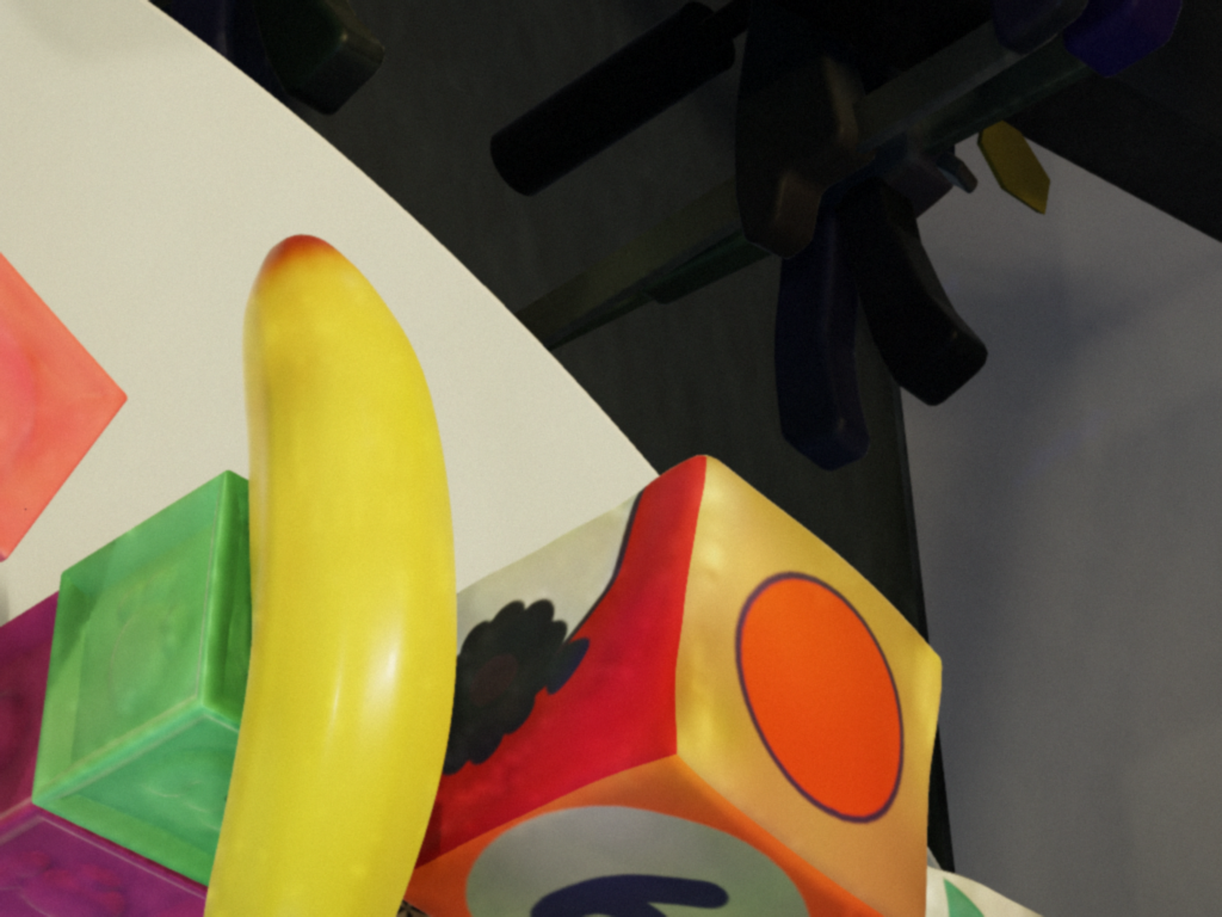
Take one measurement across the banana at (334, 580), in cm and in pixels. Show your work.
Physical size ≈ 3.8 cm
Edge pixels: (250, 575), (455, 588)
Size in pixels = √((455 − 250)² + (588 − 575)²) = 205 px
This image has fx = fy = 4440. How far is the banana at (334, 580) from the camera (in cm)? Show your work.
Distance from the camera = focal length × physical size ÷ size in pixels = 4440 × 3.8 ÷ 205 = 82.3 cm
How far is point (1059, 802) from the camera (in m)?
2.355
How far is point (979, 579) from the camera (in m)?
2.449
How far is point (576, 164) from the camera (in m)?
1.389
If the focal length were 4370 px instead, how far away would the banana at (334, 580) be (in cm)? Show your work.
Distance from the camera = focal length × physical size ÷ size in pixels = 4370 × 3.8 ÷ 205 = 81.0 cm
